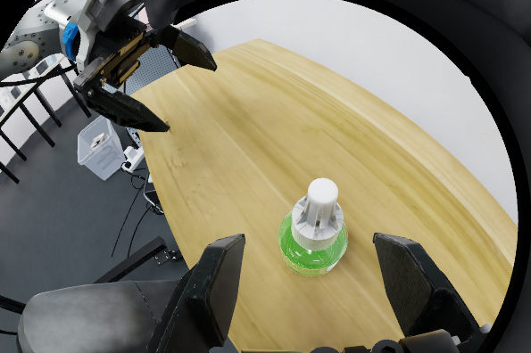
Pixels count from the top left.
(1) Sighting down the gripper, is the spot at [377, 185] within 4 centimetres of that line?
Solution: no
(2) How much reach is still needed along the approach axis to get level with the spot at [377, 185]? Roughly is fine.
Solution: 9 centimetres
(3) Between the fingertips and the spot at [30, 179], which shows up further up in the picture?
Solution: the spot at [30, 179]
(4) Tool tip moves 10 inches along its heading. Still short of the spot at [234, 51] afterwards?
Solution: yes
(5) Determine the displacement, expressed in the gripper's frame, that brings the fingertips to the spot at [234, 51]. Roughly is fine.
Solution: left: 12 centimetres, then up: 18 centimetres, then forward: 35 centimetres
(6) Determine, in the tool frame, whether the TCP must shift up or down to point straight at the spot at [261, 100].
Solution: up
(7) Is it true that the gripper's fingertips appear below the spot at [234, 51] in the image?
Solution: yes
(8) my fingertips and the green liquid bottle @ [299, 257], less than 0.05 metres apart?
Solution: yes
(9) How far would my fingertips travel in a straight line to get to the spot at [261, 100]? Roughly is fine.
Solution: 21 centimetres
